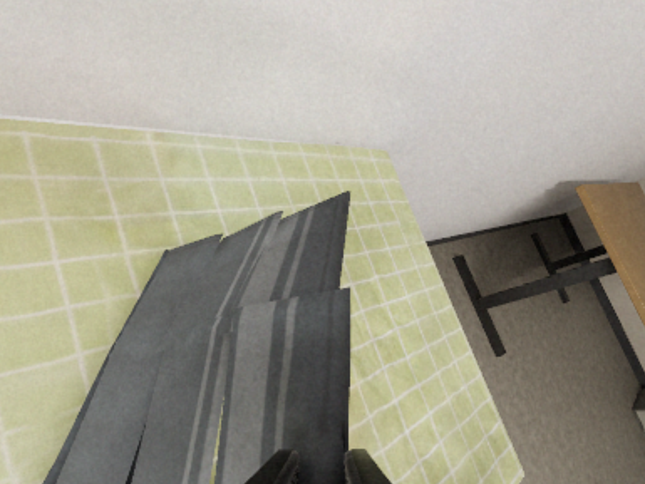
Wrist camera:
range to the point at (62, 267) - 261 millimeters
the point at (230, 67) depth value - 334 millimeters
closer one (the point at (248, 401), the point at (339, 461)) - The point at (339, 461)
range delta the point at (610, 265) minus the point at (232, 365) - 1188 millimeters
